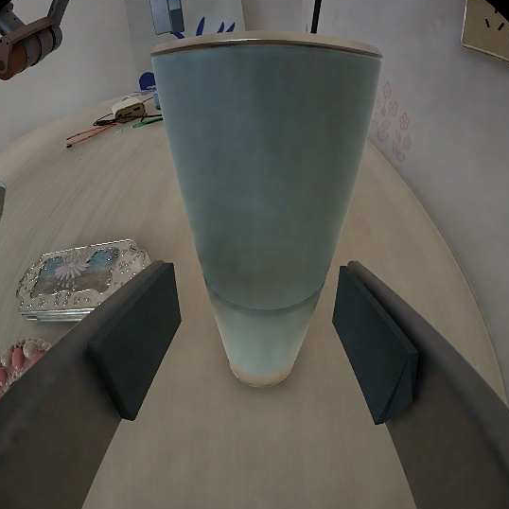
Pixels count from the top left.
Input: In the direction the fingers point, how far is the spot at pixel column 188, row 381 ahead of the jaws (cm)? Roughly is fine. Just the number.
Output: 2
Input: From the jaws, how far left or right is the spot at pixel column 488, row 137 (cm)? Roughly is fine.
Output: right by 17
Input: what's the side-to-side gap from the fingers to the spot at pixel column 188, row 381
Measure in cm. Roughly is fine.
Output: left by 3
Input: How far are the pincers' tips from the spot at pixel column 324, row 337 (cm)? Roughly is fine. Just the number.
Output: 7
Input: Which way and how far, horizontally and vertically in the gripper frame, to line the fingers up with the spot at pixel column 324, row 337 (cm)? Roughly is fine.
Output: right by 4, then down by 5
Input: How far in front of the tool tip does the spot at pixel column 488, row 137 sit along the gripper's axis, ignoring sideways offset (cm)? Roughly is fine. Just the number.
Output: 7
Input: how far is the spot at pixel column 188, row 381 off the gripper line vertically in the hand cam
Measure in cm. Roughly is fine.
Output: down by 6
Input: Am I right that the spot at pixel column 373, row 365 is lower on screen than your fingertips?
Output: yes
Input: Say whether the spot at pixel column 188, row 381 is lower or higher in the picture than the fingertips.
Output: lower
